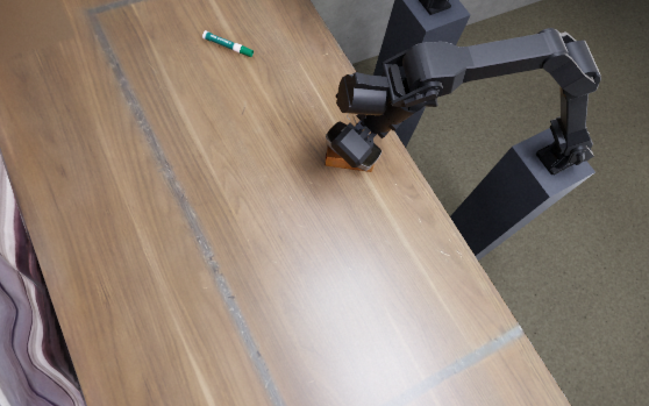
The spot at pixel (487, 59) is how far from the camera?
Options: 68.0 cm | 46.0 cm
68.0 cm
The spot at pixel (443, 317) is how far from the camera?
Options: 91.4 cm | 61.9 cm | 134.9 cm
91.4 cm
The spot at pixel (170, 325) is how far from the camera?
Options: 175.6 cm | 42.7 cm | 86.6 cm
86.6 cm
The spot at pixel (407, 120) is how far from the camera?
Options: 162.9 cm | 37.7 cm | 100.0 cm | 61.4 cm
162.9 cm
